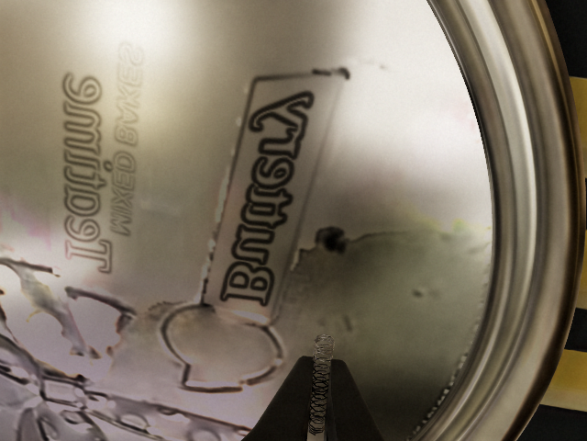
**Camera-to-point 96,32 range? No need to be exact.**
Roughly 10 cm.

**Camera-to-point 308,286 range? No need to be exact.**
Roughly 12 cm.

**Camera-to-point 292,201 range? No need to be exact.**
Roughly 11 cm.

